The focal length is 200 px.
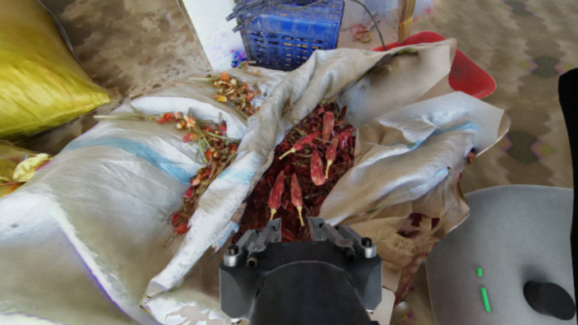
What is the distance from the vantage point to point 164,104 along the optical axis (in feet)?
1.19

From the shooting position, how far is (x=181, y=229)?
0.32m

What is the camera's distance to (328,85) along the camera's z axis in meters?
0.42

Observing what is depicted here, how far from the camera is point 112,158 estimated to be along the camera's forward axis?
11.03 inches

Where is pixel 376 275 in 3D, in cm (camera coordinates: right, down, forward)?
(4.8, 6.1, 10.4)

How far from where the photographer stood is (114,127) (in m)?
0.31

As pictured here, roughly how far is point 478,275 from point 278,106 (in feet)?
1.87

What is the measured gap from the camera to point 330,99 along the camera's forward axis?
45.7cm

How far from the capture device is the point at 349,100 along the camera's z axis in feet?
1.53

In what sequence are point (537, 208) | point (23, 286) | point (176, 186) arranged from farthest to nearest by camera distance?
point (537, 208) → point (176, 186) → point (23, 286)

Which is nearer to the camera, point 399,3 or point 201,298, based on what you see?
point 201,298

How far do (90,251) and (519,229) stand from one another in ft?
2.54

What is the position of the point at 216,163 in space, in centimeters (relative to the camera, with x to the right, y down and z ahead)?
(-12.9, 0.1, 36.4)

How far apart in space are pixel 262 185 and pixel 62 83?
1060mm

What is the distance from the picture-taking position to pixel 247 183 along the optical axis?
0.28m

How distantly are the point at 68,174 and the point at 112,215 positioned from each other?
0.220ft

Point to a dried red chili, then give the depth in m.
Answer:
[314, 171], 0.367 m

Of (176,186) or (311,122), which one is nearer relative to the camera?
(176,186)
